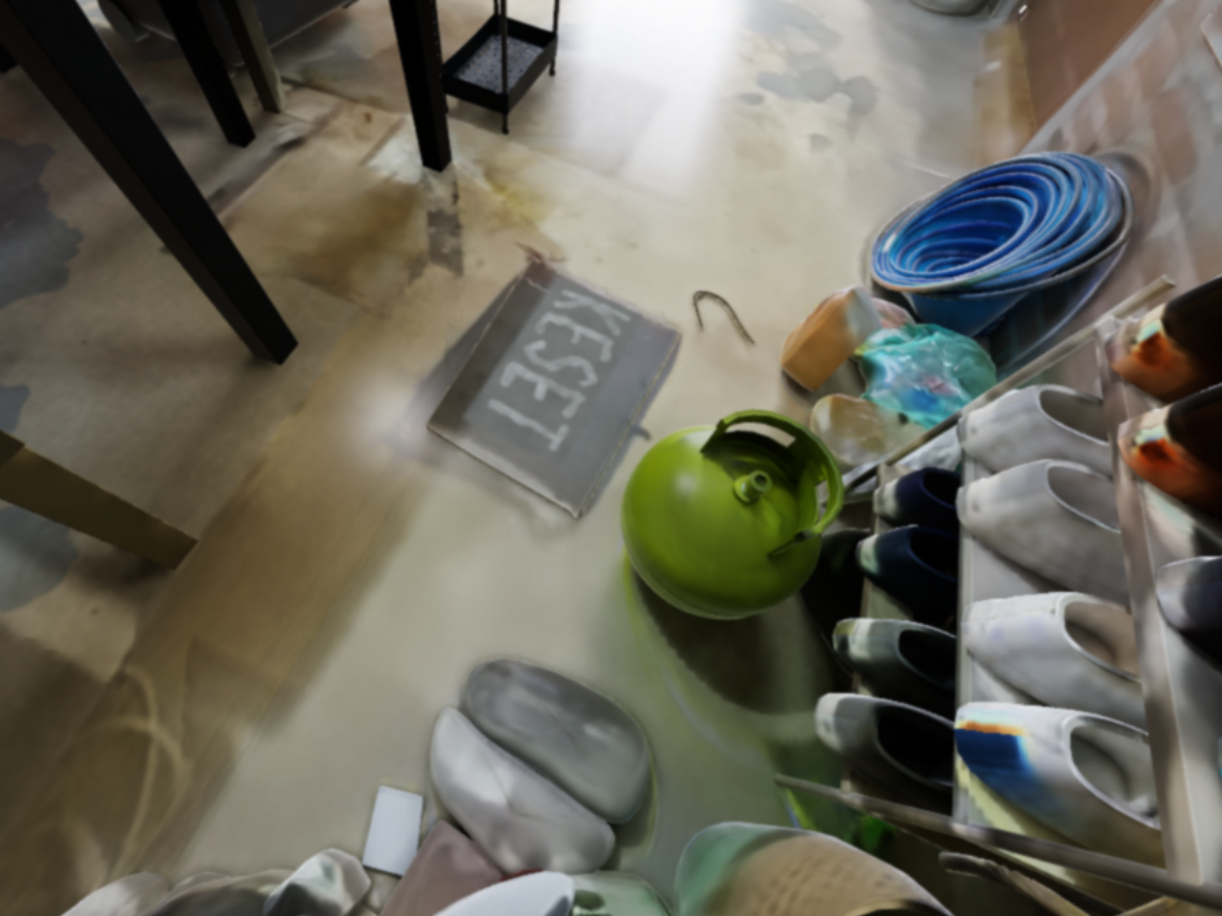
Question: I need the width of the grey doormat.
1: 554 mm
2: 330 mm
Answer: 2: 330 mm

Question: Before I do anything, I need to know how wide the green gas cylinder is.
1: 147 mm
2: 82 mm
3: 263 mm
4: 46 mm
Answer: 3: 263 mm

Question: which one is more distant the green gas cylinder or the grey doormat
1: the grey doormat
2: the green gas cylinder
Answer: 1: the grey doormat

